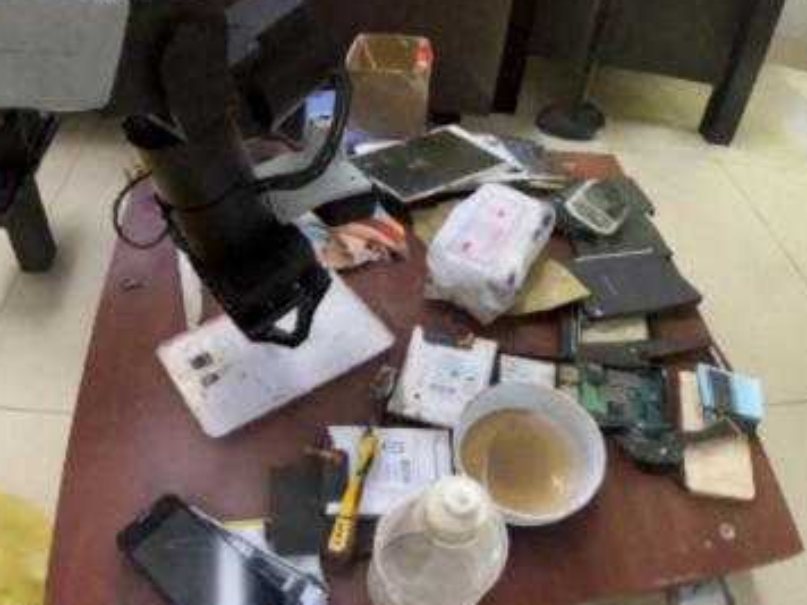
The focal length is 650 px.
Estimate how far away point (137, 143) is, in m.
0.312
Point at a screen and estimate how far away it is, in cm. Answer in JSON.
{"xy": [454, 152], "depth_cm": 73.0}
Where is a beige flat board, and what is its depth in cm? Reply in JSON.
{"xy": [708, 474], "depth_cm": 48.7}
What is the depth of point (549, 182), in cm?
73.5
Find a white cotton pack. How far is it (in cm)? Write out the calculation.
Pixel: (497, 259)
Endpoints: (441, 228), (525, 271)
Size in the image = √((525 − 441)² + (271 − 228)²) = 94 px
Real size ≈ 8.5 cm
Distance = focal length × real size / size in the image = 650 × 8.5 / 94 = 58.8 cm
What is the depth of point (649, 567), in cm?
43.4
